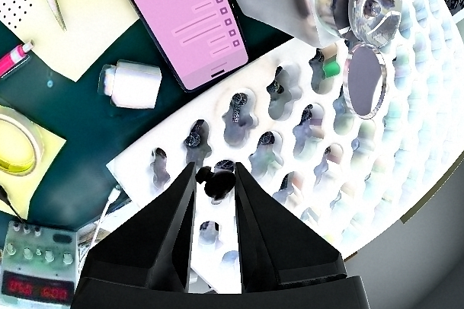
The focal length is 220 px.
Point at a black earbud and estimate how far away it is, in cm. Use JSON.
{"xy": [217, 179], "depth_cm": 10.4}
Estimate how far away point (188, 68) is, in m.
0.19
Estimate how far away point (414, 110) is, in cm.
18.6
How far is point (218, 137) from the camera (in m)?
0.20
